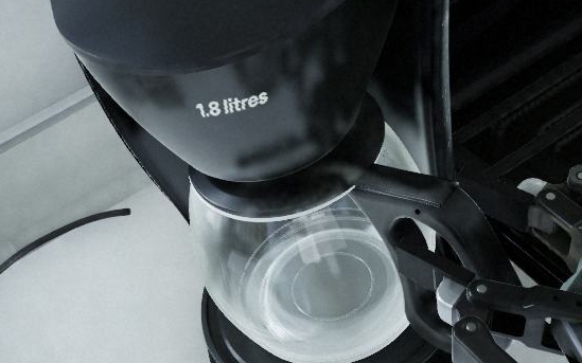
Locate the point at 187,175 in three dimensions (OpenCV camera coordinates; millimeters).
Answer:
(-67, -4, 452)

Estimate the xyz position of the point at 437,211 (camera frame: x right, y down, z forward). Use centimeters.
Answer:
(6.7, 1.4, 32.0)

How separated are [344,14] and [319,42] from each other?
1.5 cm

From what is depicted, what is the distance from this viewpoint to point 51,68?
0.607 m

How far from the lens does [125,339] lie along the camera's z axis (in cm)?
55.5

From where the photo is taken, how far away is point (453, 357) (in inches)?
11.76

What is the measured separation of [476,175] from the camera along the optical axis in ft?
1.124

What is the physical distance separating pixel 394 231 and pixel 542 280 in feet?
0.739

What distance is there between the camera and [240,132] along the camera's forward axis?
297 millimetres

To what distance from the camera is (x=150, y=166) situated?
418 mm

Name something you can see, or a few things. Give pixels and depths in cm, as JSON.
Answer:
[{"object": "stove grate", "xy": [545, 36], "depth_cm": 64.0}]

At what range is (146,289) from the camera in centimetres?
58.6

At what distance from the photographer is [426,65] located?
1.131ft

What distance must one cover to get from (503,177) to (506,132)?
95 millimetres
